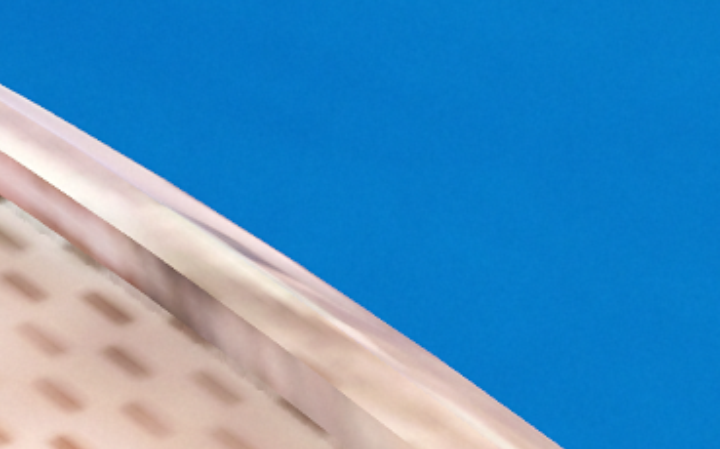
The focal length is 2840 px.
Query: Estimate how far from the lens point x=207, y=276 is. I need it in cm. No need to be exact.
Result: 45
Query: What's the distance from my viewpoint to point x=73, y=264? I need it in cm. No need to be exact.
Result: 46
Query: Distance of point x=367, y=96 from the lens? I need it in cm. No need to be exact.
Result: 57
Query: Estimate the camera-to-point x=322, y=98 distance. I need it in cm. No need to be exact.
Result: 58
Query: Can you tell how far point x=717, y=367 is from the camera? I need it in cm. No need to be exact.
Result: 57
